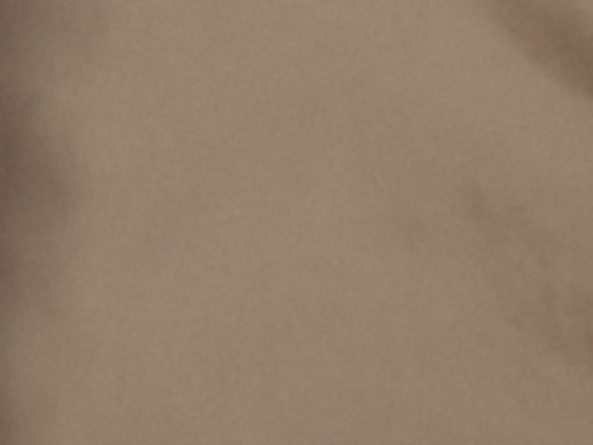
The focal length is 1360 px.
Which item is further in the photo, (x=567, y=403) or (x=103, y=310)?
(x=567, y=403)

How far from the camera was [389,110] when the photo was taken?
0.163 m

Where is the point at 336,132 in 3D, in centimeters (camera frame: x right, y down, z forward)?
(0.5, -1.0, 15.6)

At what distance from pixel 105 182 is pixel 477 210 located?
0.192 ft

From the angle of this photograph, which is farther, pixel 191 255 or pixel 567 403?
pixel 567 403

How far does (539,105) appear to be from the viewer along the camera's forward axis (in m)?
0.182

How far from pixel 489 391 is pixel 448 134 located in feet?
0.104

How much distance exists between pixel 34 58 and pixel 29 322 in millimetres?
26

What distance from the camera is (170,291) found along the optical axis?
5.07 inches

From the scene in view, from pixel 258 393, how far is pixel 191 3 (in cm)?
4.0

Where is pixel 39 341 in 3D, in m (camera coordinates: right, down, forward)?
(-0.022, 0.010, 0.117)

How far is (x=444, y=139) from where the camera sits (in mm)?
167

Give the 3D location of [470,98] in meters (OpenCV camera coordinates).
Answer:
(0.022, -0.016, 0.173)

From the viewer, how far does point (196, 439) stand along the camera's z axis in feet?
0.413

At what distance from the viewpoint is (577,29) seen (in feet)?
0.630

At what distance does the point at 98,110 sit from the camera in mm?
125

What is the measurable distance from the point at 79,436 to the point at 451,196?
0.217 feet

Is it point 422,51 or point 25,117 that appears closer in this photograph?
point 25,117

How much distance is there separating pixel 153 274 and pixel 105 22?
24 mm

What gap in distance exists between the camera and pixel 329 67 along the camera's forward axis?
0.157m

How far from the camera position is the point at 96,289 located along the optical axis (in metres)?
0.120
